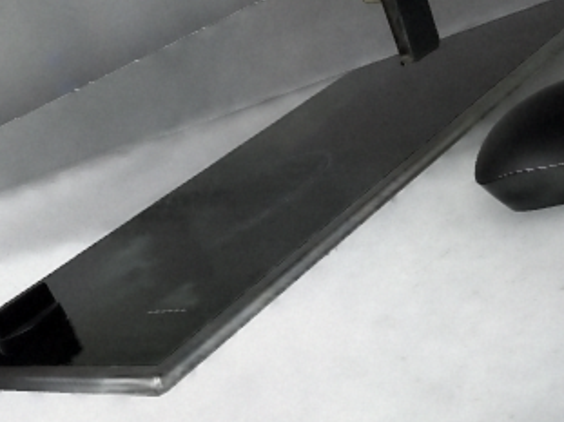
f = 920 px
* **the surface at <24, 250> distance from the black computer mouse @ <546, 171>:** 624 millimetres.
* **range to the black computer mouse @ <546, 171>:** 334 millimetres.
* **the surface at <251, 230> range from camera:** 495 millimetres.
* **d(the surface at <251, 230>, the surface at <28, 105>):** 1022 millimetres.
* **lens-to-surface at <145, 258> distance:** 553 millimetres.
